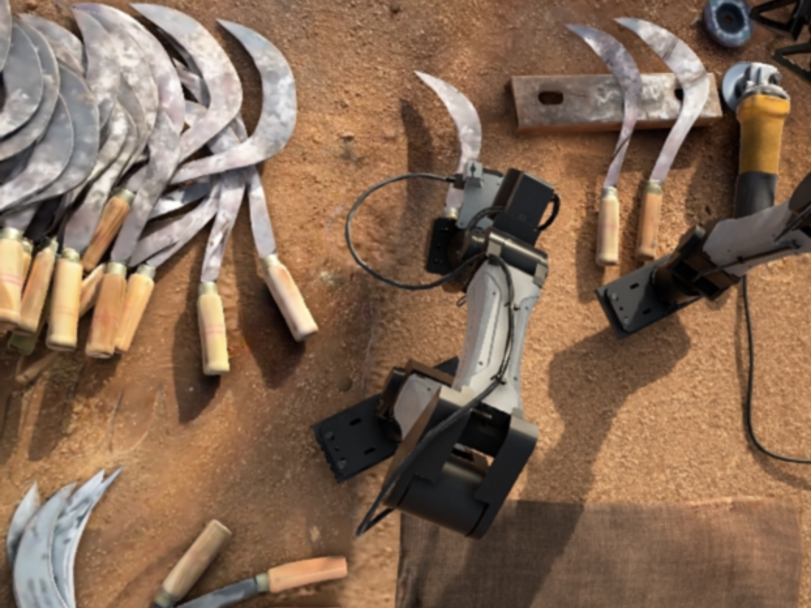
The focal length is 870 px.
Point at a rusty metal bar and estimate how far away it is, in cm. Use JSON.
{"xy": [589, 97], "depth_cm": 129.4}
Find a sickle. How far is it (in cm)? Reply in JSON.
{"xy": [164, 163], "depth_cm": 108.5}
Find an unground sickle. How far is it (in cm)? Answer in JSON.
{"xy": [471, 132], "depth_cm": 120.0}
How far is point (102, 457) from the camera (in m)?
1.036
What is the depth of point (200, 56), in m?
1.142
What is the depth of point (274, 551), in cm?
107.9
